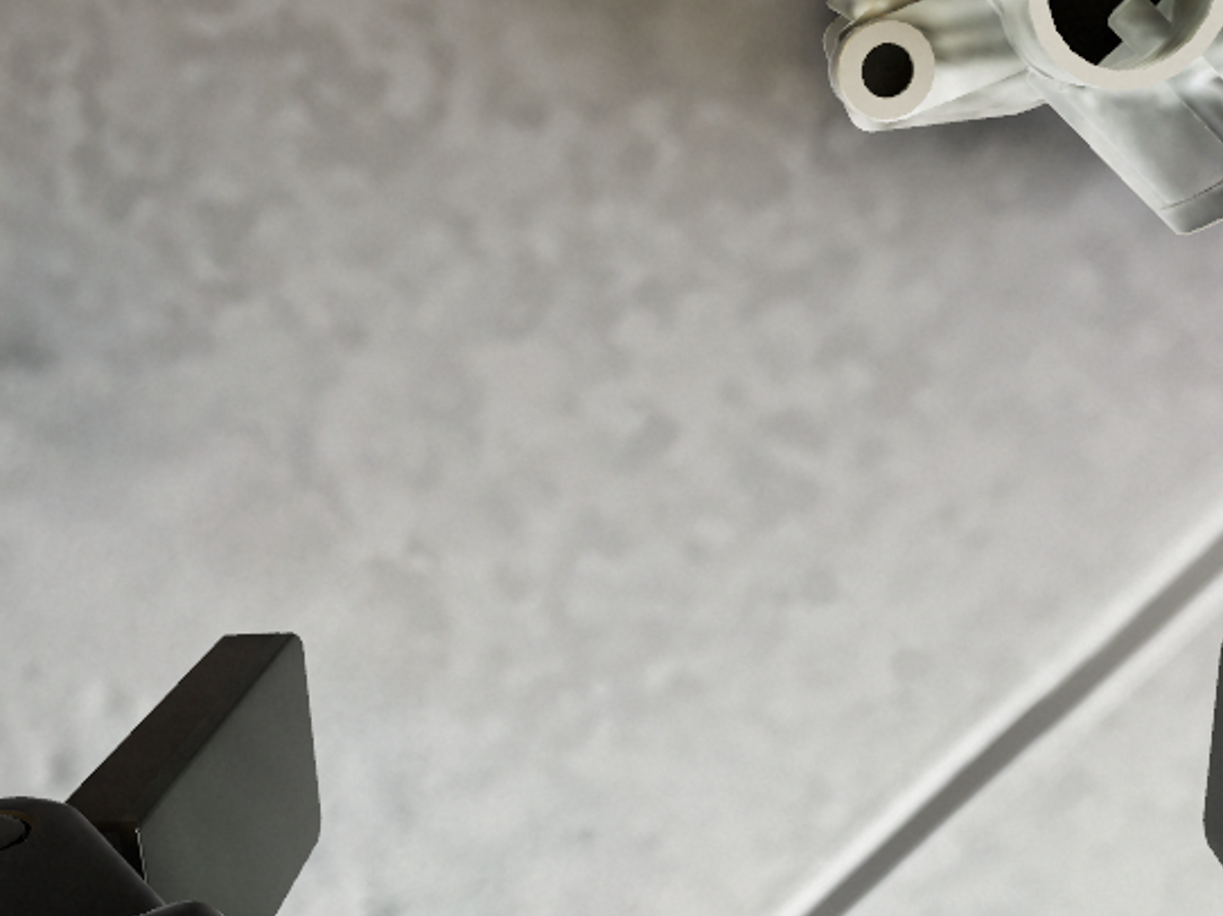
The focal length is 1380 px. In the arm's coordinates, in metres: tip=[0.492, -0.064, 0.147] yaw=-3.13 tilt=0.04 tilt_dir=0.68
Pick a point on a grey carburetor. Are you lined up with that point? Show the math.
Grey carburetor: at (1201, 100)
Going straight down, the gripper lands at: (765, 375)
Error right in the picture: about 0.066 m
Error up in the picture: about 0.054 m
Picture right, in the arm's axes = (cos(yaw), sin(yaw)) = (cos(-3.13), sin(-3.13)) = (-1.000, -0.012)
Picture up, in the arm's axes = (-sin(yaw), cos(yaw)) = (0.012, -1.000)
Move = error right * picture right + error up * picture up = 0.066 * (-1.000, -0.012) + 0.054 * (0.012, -1.000) = (-0.065, -0.055) m
New position = tip + move = (0.492, -0.064) + (-0.065, -0.055) = (0.427, -0.119) m
Distance to move = sqrt((-0.065)^2 + (-0.055)^2) = 0.085 m
Lined up (within 0.02 m)? 0.085 >= 0.02, so no
